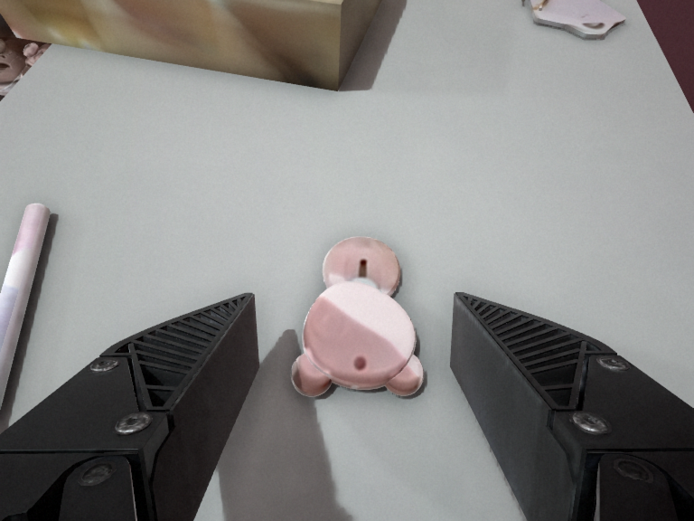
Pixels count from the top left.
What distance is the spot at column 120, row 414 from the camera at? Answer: 2.6 inches
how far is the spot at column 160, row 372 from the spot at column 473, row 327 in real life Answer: 3.1 inches
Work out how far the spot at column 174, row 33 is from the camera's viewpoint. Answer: 8.9 inches
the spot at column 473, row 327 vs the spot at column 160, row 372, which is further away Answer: the spot at column 473, row 327
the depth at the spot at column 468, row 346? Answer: 4.5 inches
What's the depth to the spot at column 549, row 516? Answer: 2.7 inches
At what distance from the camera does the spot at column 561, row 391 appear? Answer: 2.9 inches
